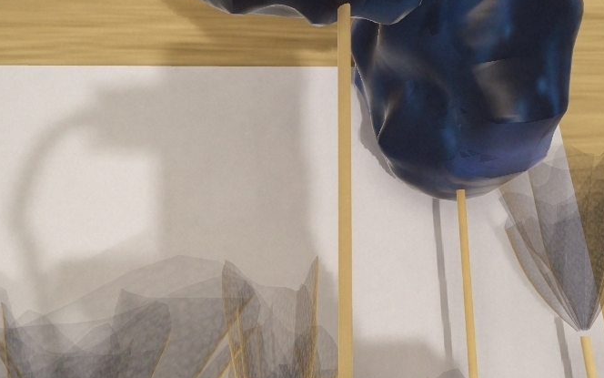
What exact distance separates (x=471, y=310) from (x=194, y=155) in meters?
0.106

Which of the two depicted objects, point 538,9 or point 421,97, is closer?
point 538,9

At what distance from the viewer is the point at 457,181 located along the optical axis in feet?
0.520

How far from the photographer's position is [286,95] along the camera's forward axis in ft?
0.657

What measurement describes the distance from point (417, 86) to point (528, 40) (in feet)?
0.105

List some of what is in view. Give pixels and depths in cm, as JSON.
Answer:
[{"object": "dark blue artificial flower", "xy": [469, 32], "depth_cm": 13.4}]

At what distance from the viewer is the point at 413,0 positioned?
11.1 centimetres

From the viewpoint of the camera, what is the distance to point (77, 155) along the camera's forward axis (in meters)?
0.186

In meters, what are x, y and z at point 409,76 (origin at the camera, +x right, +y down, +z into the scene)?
(0.032, -0.033, 0.157)

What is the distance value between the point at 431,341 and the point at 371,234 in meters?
0.040

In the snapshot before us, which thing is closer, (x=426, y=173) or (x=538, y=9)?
(x=538, y=9)

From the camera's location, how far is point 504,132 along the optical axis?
0.139 m

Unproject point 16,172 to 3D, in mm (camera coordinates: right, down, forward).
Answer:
(-94, -5, 183)

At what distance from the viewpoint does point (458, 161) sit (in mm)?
151

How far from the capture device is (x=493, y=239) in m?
0.183

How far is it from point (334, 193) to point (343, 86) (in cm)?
8.5

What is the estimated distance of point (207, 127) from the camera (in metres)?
0.193

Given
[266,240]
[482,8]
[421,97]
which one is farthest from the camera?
[266,240]
